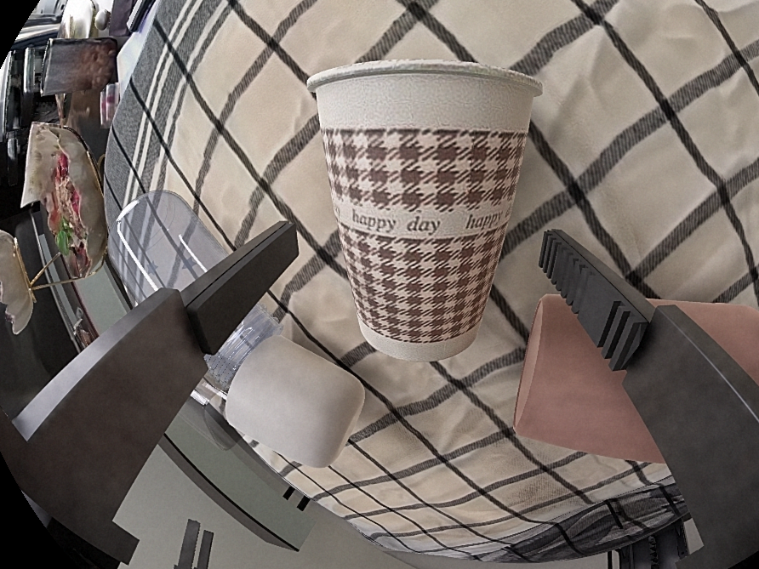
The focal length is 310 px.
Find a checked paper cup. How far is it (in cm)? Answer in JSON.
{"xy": [453, 122], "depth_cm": 6.5}
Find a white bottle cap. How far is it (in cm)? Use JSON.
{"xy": [278, 382], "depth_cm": 14.2}
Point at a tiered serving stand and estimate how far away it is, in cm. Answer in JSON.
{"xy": [71, 173], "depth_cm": 23.5}
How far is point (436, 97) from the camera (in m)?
0.062
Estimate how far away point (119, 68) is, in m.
0.277
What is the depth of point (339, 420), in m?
0.140
